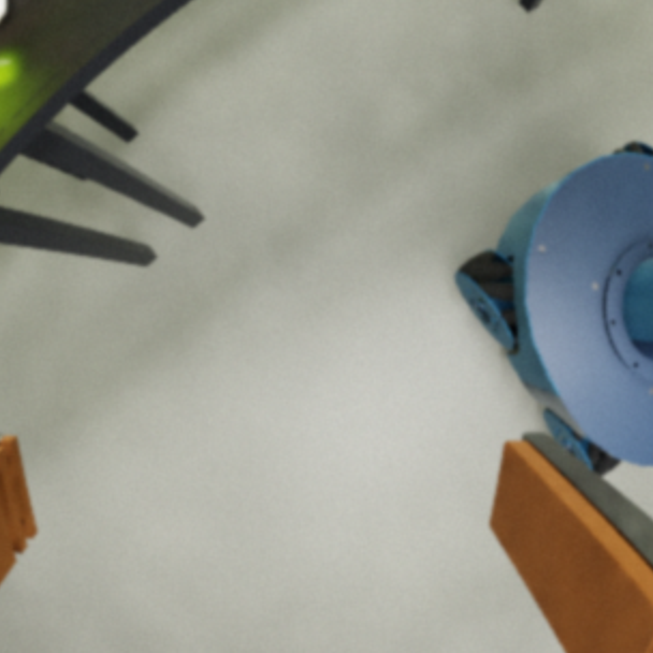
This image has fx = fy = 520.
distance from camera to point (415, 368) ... 109 centimeters.
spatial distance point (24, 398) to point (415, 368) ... 94 centimeters.
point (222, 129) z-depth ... 109 centimeters.
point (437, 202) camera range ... 108 centimeters.
